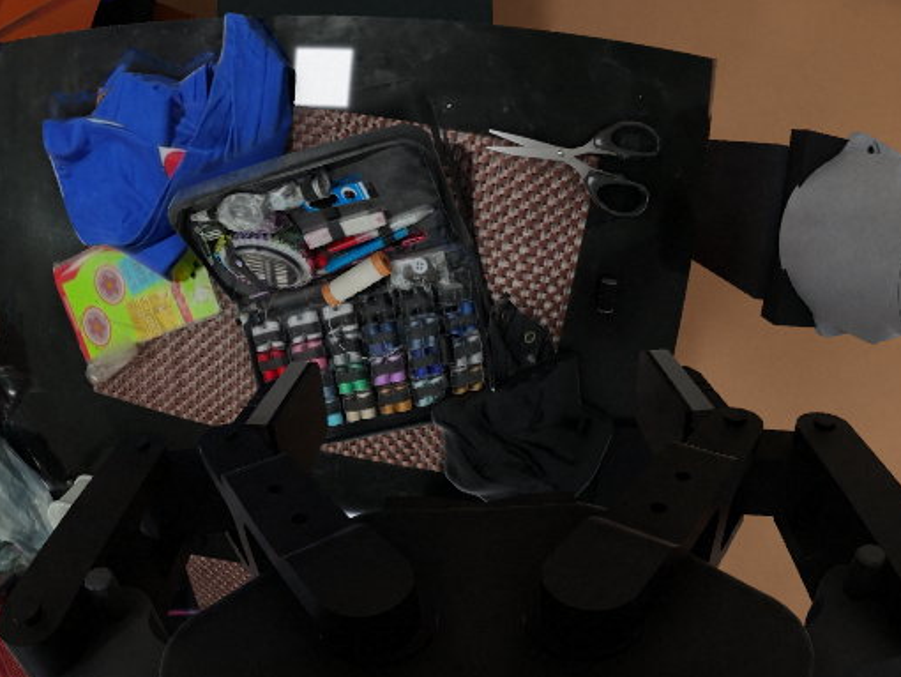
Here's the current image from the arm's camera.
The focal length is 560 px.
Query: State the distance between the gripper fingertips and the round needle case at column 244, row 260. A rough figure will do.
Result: Around 30 centimeters, I'd say.
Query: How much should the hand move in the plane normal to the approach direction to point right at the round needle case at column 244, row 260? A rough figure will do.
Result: The alignment correction needed for the round needle case at column 244, row 260 in the gripper frame is 17 centimeters to the left and 2 centimeters down.
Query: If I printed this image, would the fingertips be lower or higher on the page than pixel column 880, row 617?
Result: In the image, the fingertips appear higher than pixel column 880, row 617.
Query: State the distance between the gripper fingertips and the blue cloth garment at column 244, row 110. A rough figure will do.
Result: Around 32 centimeters, I'd say.
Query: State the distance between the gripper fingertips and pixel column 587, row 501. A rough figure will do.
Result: Around 42 centimeters, I'd say.
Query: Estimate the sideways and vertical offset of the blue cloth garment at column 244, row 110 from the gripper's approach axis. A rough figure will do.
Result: It's 17 centimeters to the left and 9 centimeters up in the gripper's frame.
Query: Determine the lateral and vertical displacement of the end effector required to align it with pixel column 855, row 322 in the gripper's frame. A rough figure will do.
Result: The in-plane displacement from the gripper axis to pixel column 855, row 322 amounts to 29 centimeters to the right and 7 centimeters down.
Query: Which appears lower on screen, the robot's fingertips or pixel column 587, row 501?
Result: Pixel column 587, row 501 is lower in the photo.
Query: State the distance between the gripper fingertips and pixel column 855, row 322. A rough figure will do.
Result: Around 37 centimeters, I'd say.
